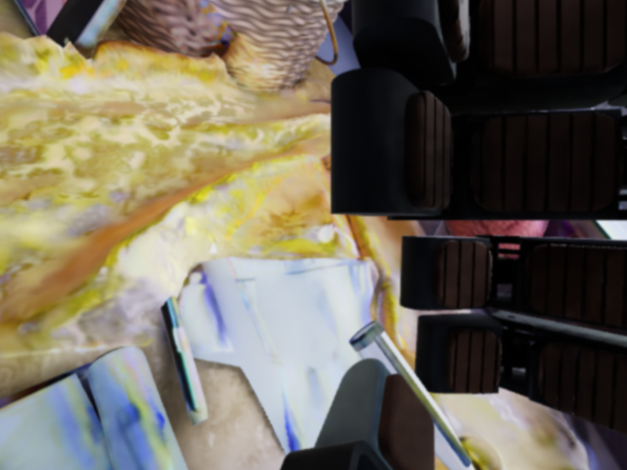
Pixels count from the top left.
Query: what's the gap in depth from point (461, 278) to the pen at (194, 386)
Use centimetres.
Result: 7.8
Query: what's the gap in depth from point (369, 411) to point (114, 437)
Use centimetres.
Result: 6.7
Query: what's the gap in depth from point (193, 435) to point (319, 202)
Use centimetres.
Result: 9.8
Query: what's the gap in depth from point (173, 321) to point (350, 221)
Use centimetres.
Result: 10.5
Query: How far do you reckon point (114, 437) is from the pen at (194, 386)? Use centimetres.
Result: 3.4
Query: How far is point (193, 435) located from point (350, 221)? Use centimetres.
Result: 18.3
